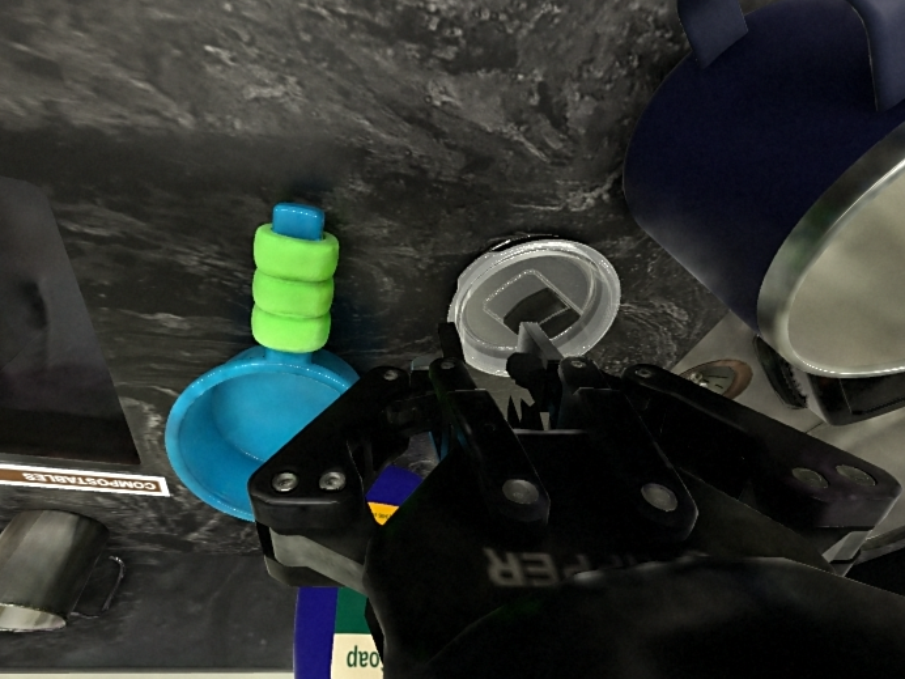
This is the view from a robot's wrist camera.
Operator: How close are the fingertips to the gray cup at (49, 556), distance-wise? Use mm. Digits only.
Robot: 425
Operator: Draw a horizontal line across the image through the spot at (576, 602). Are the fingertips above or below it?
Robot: above
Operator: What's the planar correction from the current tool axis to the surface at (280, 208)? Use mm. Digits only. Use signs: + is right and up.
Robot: [-86, 56]
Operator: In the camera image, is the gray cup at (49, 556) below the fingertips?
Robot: yes
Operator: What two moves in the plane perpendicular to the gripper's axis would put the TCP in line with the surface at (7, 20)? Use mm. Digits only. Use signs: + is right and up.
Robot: [-172, 117]
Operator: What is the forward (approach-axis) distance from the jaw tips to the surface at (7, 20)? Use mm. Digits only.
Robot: 13
